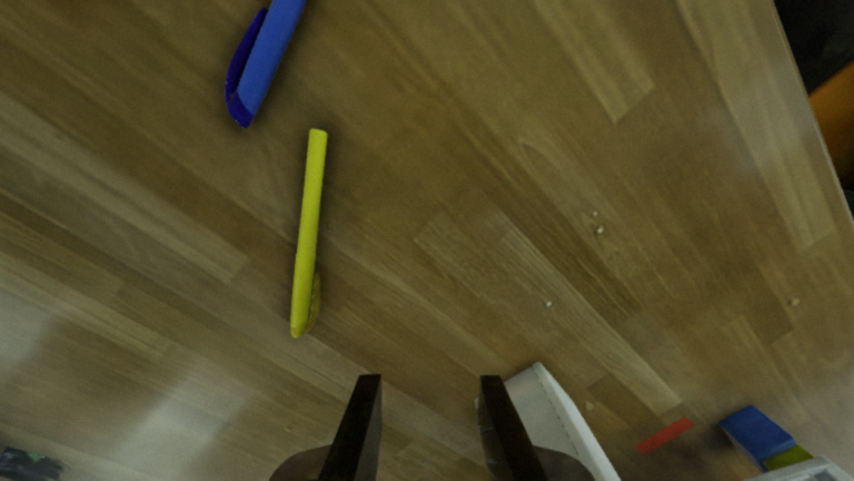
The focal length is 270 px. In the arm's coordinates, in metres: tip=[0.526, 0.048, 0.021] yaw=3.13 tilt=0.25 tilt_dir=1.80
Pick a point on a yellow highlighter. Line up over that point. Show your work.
Yellow highlighter: pixel (309, 193)
Spot straight below the gripper: (418, 265)
Offset right in the picture: about -0.061 m
Offset up in the picture: about 0.053 m
Picture right, in the arm's axes = (cos(yaw), sin(yaw)) = (cos(3.13), sin(3.13)) = (-1.000, 0.012)
Picture up, in the arm's axes = (-sin(yaw), cos(yaw)) = (-0.012, -1.000)
Move = offset right * picture right + offset up * picture up = -0.061 * (-1.000, 0.012) + 0.053 * (-0.012, -1.000) = (0.060, -0.054) m
Goal = tip + move = (0.526, 0.048) + (0.060, -0.054) = (0.586, -0.006) m
Length of the move = sqrt(0.060^2 + (-0.054)^2) = 0.081 m
Lined up to begin with (within 0.02 m)? 0.081 >= 0.02, so no
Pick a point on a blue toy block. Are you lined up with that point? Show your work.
Blue toy block: pixel (756, 430)
Spot straight below the gripper: (418, 265)
Offset right in the picture: about 0.312 m
Offset up in the picture: about -0.172 m
Picture right, in the arm's axes = (cos(yaw), sin(yaw)) = (cos(3.13), sin(3.13)) = (-1.000, 0.012)
Picture up, in the arm's axes = (-sin(yaw), cos(yaw)) = (-0.012, -1.000)
Move = offset right * picture right + offset up * picture up = 0.312 * (-1.000, 0.012) + (-0.172) * (-0.012, -1.000) = (-0.310, 0.176) m
Goal = tip + move = (0.526, 0.048) + (-0.310, 0.176) = (0.216, 0.224) m
Length of the move = sqrt((-0.310)^2 + 0.176^2) = 0.356 m
Lined up (within 0.02 m)? 0.356 >= 0.02, so no
